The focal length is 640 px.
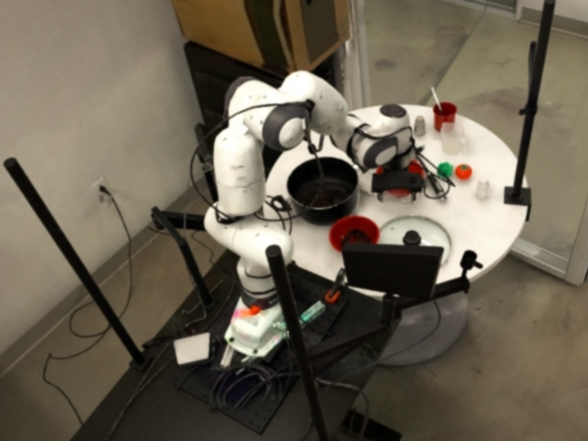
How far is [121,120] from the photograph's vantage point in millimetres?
2786

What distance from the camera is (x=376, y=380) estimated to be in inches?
100.77

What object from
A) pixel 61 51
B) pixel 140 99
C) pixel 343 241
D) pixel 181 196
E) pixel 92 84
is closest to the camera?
pixel 343 241

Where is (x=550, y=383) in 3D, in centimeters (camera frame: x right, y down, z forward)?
(98.3, 62.4, 244.5)

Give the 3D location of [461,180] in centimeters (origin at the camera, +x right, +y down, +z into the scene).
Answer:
(58.0, -13.7, 221.1)

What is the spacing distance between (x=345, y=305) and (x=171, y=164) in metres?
1.585

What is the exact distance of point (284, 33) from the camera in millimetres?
2230

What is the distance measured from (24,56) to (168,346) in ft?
4.040

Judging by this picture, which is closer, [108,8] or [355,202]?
[355,202]

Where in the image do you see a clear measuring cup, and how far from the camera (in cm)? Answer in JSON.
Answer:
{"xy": [450, 136], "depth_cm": 232.6}

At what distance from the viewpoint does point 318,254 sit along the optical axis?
2.090m

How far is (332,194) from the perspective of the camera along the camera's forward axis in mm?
2245

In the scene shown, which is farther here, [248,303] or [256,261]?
[248,303]

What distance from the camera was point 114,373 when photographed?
2.763 m

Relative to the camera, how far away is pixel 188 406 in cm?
170.7

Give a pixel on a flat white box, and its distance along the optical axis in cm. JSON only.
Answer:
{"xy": [198, 351], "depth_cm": 177.3}

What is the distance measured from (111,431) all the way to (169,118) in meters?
1.674

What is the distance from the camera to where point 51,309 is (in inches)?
114.95

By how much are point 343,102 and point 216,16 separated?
1.162 meters

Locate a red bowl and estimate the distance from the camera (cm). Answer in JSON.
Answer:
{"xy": [341, 224], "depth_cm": 210.5}
